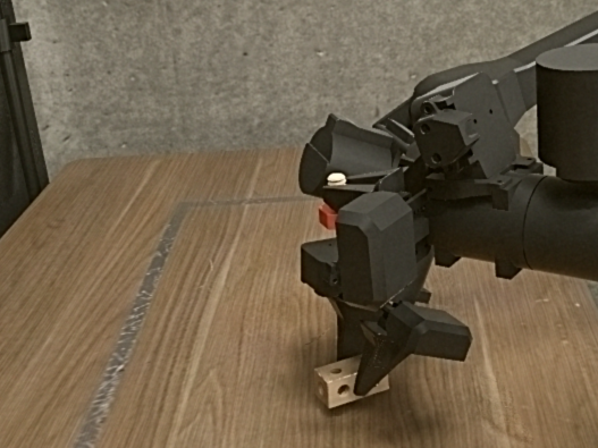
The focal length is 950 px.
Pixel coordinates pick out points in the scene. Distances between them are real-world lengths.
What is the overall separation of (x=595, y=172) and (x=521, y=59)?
29.5 centimetres

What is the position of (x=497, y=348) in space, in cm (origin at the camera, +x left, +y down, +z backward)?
(-18.8, 11.9, -90.8)

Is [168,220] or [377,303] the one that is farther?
[168,220]

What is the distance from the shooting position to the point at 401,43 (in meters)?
1.432

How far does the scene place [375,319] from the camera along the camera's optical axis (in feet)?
2.787

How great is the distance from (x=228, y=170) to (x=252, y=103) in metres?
0.130

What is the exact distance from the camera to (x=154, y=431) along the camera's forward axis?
0.828m

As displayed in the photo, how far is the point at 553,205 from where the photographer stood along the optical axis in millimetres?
535

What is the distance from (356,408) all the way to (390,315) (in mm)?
123

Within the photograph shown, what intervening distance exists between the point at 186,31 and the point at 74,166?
0.280 meters

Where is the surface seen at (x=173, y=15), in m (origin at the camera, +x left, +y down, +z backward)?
(0.191, -0.317, -1.442)

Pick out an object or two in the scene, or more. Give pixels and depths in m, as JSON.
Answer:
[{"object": "wooden block", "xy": [342, 373], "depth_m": 0.818}]

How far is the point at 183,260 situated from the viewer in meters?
1.147

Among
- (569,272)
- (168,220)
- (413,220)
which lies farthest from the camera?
(168,220)

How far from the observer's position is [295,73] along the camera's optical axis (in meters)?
1.463

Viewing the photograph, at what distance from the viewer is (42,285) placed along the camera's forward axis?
111.5cm

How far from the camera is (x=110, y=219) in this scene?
128.6 cm

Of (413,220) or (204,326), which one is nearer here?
(413,220)
